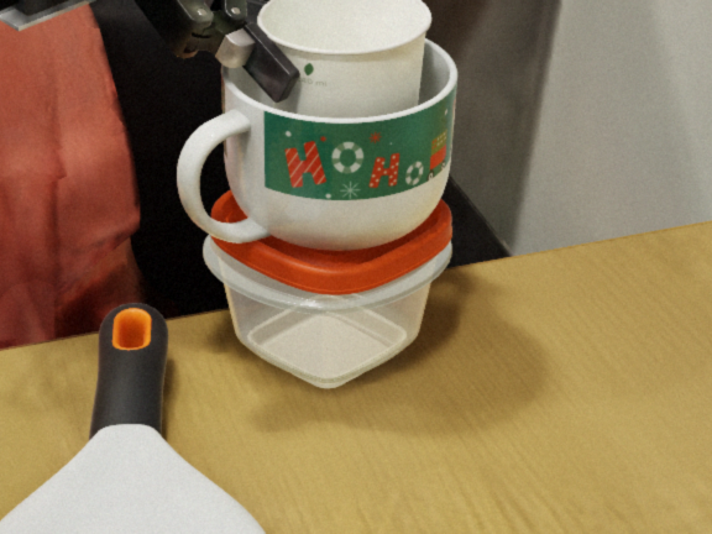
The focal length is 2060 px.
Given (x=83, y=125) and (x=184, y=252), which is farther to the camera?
(x=184, y=252)

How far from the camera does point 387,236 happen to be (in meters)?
1.04

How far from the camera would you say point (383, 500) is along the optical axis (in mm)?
1011

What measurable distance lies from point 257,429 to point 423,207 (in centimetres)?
14.4

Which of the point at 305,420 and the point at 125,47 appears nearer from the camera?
the point at 305,420

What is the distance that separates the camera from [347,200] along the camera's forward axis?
101.6cm

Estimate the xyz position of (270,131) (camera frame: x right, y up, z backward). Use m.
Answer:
(-0.042, 0.066, -1.006)

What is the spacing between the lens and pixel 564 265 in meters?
1.21

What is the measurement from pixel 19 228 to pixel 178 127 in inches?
5.89

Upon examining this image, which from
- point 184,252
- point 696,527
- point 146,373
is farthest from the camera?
point 184,252

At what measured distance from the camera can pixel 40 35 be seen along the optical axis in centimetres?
131.9

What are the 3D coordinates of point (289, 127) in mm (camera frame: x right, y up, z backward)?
(-32, 68, -999)

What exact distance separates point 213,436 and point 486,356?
0.16m

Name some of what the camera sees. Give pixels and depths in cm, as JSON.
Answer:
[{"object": "clear plastic container", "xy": [299, 318], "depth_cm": 105.7}, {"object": "white mug", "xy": [275, 173], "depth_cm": 101.7}]

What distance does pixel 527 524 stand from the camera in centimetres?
99.4

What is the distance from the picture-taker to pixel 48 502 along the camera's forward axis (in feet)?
3.19

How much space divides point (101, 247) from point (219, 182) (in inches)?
4.61

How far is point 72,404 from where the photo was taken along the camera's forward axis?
3.558 ft
